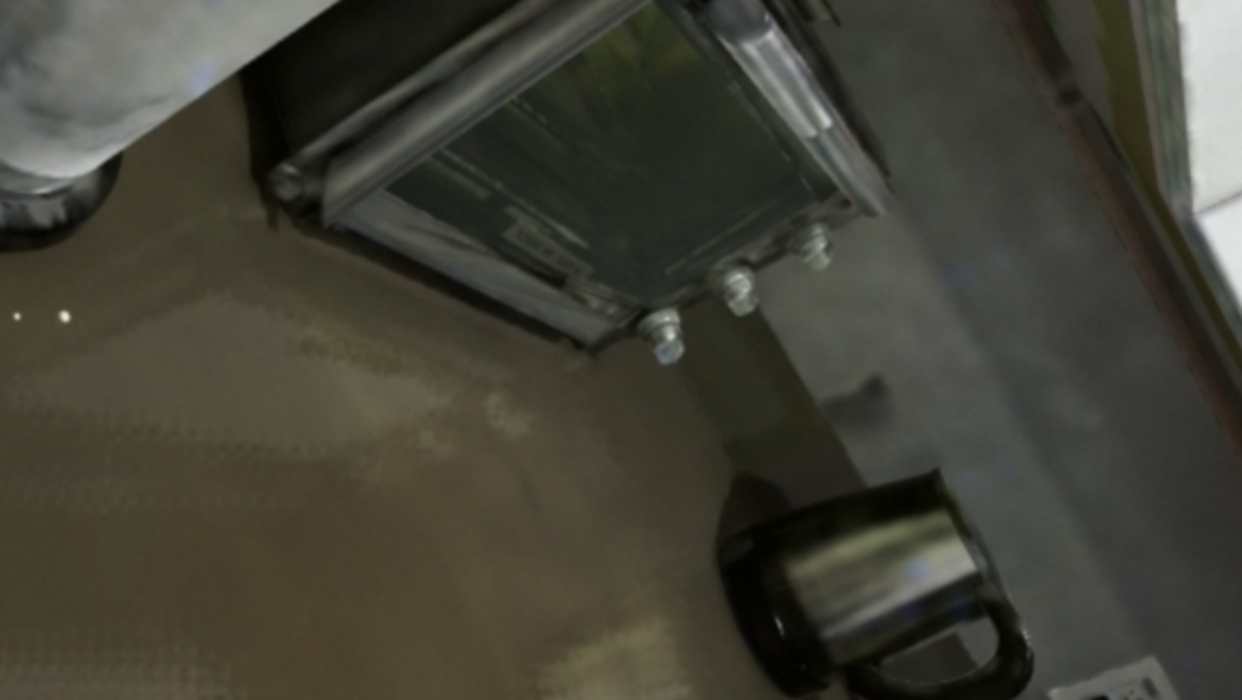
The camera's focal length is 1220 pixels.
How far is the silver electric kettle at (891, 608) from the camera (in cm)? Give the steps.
Physical span ≈ 17.2 cm
Edges: (798, 653), (993, 560)
Apparent span = sqrt((993 - 798)^2 + (653 - 560)^2) = 216 px
Distance = focal length * physical span / apparent span = 1220 * 17.2 / 216 = 97.1 cm
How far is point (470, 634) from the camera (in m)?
0.637
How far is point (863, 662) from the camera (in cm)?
99.9
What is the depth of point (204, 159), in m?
0.637
